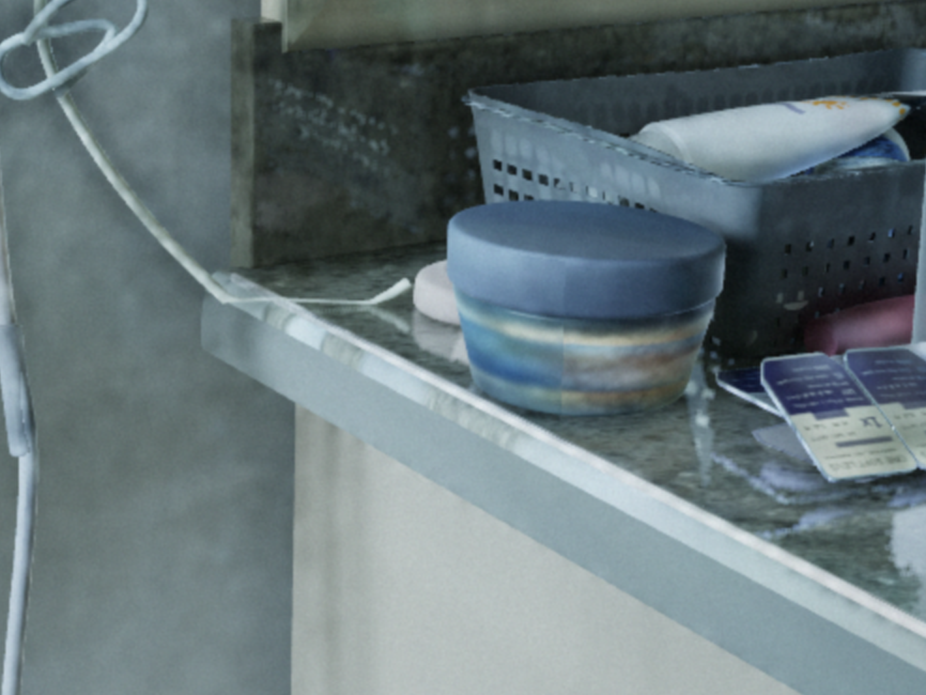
<question>Measure the width of the blue cream jar from the image.
A. 7.2 centimeters
B. 3.5 centimeters</question>
<answer>A</answer>
